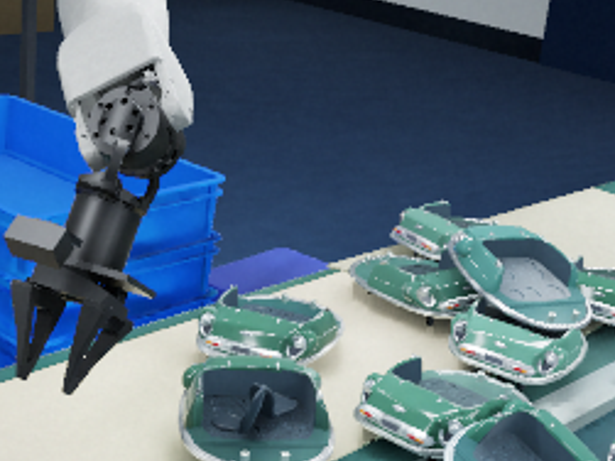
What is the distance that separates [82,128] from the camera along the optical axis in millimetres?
1060

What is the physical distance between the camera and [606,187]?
2.234 metres

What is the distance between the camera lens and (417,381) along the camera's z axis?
4.332 feet

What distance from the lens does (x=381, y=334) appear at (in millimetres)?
1511

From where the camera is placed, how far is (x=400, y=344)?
1489 millimetres

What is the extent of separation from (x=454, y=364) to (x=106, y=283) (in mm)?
540

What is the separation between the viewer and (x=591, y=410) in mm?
1382

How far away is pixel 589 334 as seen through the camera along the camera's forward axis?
158.3 cm

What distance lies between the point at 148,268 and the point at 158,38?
2.990 feet

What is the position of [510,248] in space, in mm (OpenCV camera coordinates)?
(249, 23, 1534)

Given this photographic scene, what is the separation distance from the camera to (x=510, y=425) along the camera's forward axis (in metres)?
1.192

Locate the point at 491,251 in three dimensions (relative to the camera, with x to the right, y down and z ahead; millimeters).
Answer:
(222, 25, 1519)

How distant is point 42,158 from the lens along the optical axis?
92.63 inches

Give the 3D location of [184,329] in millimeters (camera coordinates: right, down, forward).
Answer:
(-142, 116, 1468)

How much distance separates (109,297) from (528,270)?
2.253 ft

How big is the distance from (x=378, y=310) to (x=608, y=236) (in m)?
0.543
